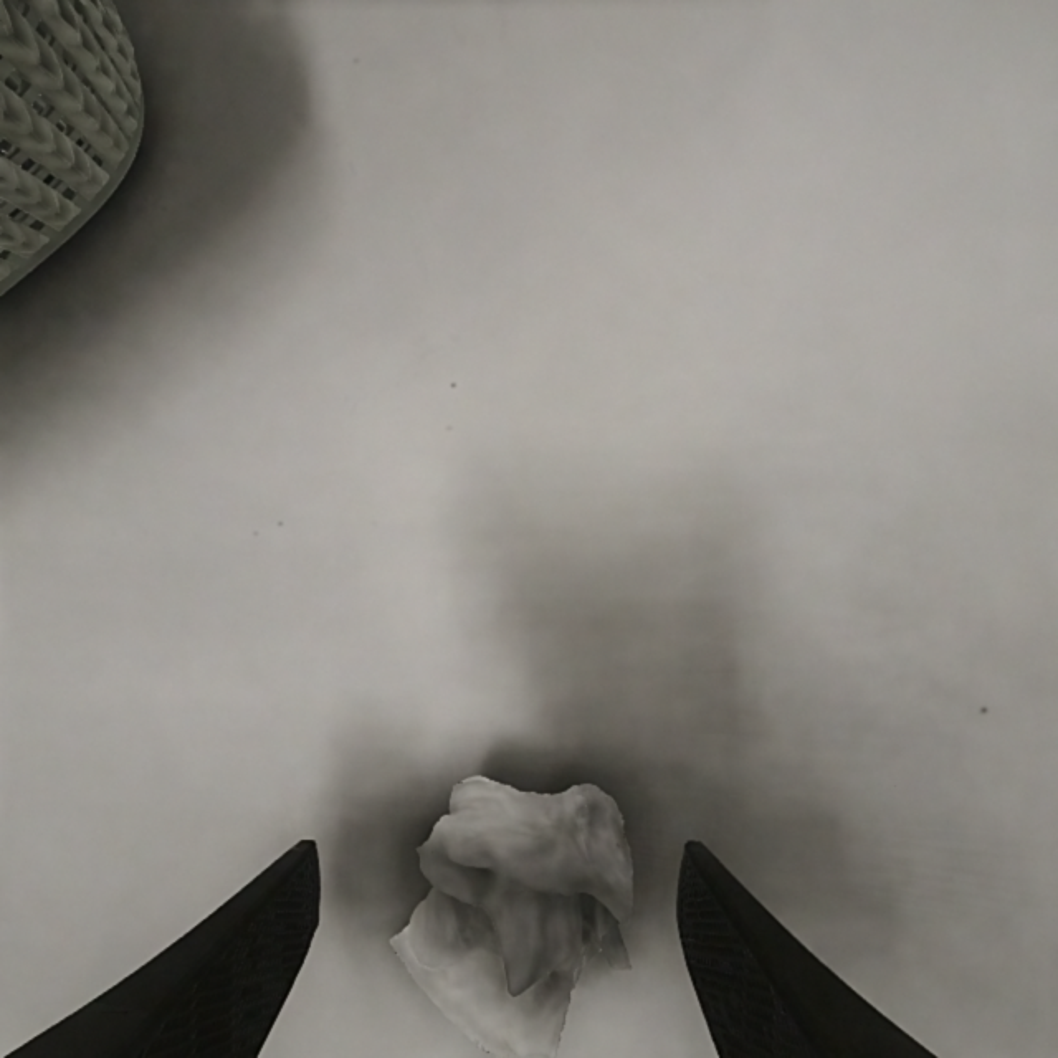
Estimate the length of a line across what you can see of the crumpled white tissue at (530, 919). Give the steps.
Physical size ≈ 5.2 cm
Endpoints: (413, 910), (618, 926)
Size in pixels = √((618 − 413)² + (926 − 910)²) = 206 px
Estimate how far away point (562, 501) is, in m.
0.110
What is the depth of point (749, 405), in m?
0.110
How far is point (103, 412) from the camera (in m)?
0.109
